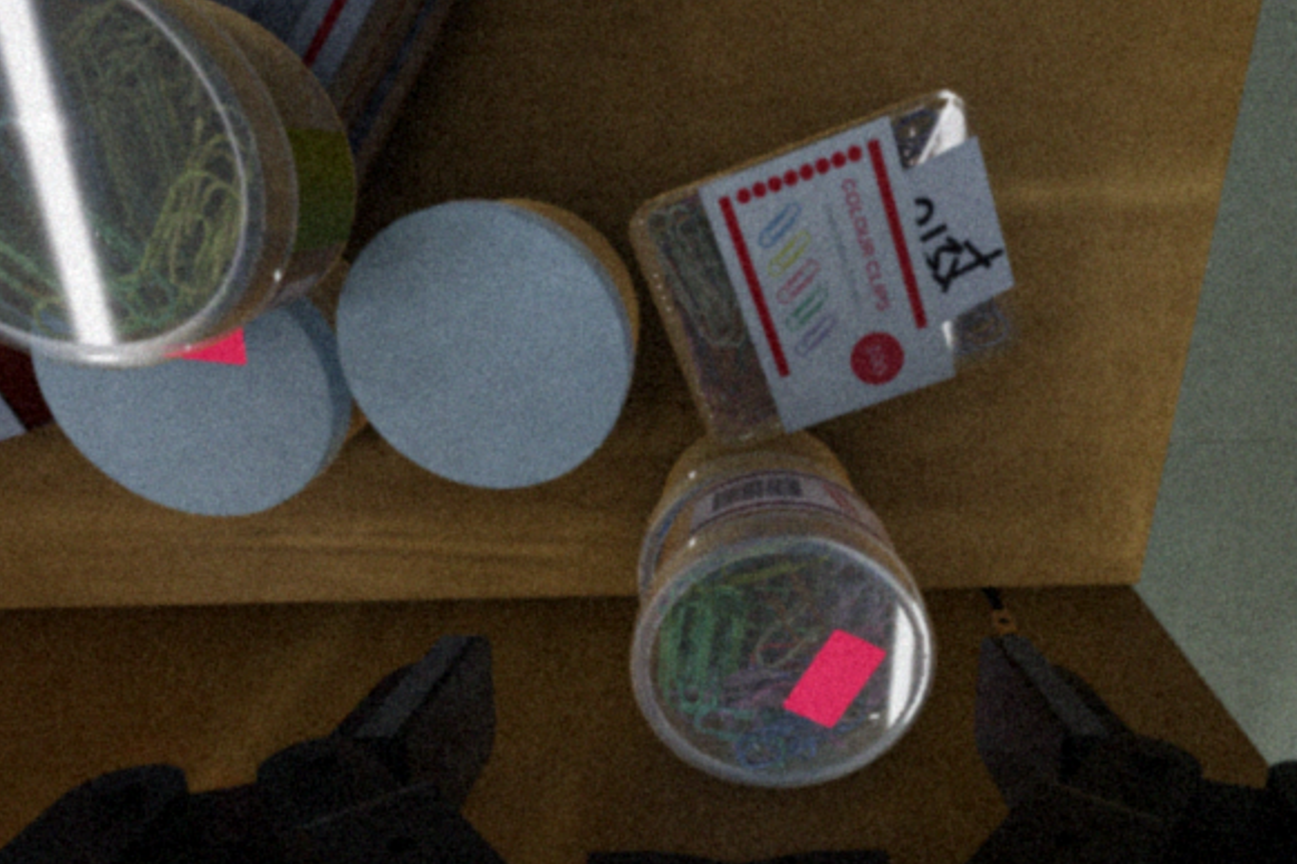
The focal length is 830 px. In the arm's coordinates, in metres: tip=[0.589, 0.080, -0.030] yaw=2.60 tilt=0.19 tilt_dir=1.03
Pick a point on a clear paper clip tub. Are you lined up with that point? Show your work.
Clear paper clip tub: pixel (757, 496)
Spot straight below the gripper: (737, 643)
Gap right in the picture ≈ 0.004 m
Gap up in the picture ≈ 0.021 m
Picture right, in the arm's axes = (cos(yaw), sin(yaw)) = (cos(2.60), sin(2.60)) = (-0.857, 0.516)
Picture up, in the arm's axes = (-sin(yaw), cos(yaw)) = (-0.516, -0.857)
Move = gap right × picture right + gap up × picture up = 0.004 × (-0.857, 0.516) + 0.021 × (-0.516, -0.857) = (-0.014, -0.016) m
Target = tip + move = (0.589, 0.080) + (-0.014, -0.016) = (0.575, 0.064) m
Length of the move = √((-0.014)² + (-0.016)²) = 0.021 m
Lined up (within 0.02 m)? 0.021 ≥ 0.02, so no
